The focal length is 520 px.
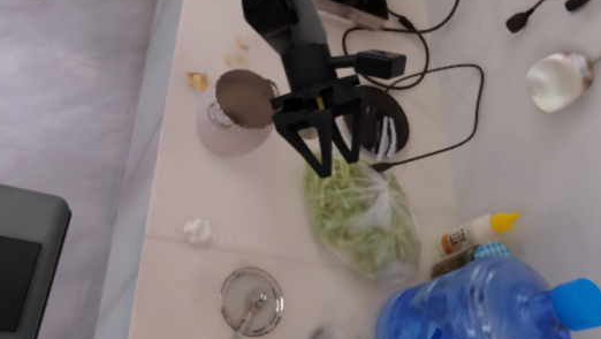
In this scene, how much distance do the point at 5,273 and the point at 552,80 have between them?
1.17 m

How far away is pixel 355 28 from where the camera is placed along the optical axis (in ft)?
3.77

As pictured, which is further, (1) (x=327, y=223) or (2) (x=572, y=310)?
(1) (x=327, y=223)

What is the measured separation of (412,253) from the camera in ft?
3.05

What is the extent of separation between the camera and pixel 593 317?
23.75 inches

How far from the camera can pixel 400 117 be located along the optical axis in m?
1.08

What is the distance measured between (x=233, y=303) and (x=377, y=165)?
1.154 feet

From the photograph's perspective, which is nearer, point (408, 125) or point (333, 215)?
point (333, 215)

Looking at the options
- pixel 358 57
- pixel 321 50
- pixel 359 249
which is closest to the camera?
pixel 358 57

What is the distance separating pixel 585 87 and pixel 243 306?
624 millimetres

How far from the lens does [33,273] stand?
1194 millimetres

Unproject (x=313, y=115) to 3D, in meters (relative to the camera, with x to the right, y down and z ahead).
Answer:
(0.014, -0.056, 0.549)

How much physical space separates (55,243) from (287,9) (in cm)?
97.2

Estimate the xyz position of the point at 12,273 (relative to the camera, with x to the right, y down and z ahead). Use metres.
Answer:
(-0.636, 0.230, 1.168)

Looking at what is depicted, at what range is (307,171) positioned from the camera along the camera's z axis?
0.91m

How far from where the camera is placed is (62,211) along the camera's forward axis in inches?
50.67

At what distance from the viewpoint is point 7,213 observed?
122.1cm
